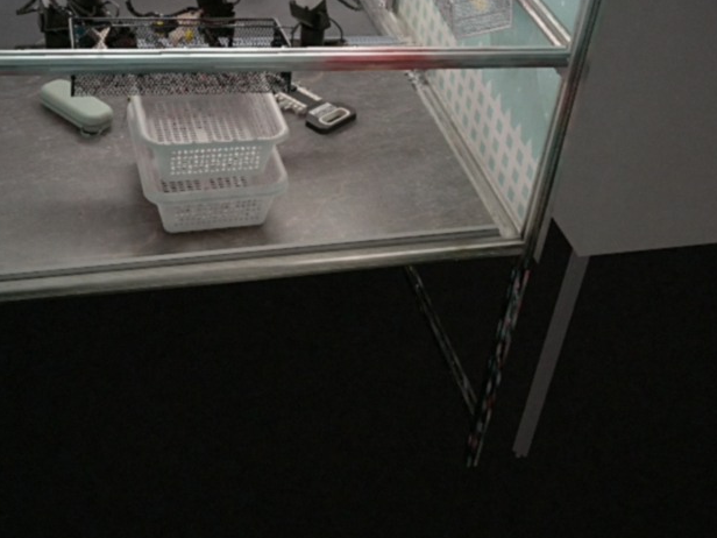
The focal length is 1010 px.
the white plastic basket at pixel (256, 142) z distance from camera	1.85 meters
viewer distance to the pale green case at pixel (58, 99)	2.21 meters
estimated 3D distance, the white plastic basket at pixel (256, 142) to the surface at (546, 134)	0.57 meters
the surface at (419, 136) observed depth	2.34 meters
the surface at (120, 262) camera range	1.91 meters
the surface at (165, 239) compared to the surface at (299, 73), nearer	the surface at (165, 239)
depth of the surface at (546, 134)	1.96 meters
